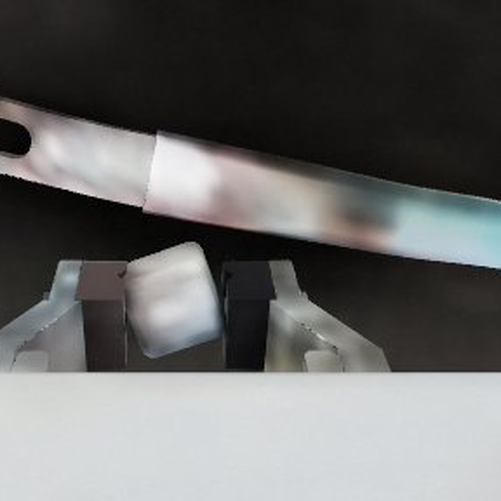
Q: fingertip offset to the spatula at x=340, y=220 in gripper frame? right: 4.1 cm, up: 0.5 cm, forward: 2.2 cm
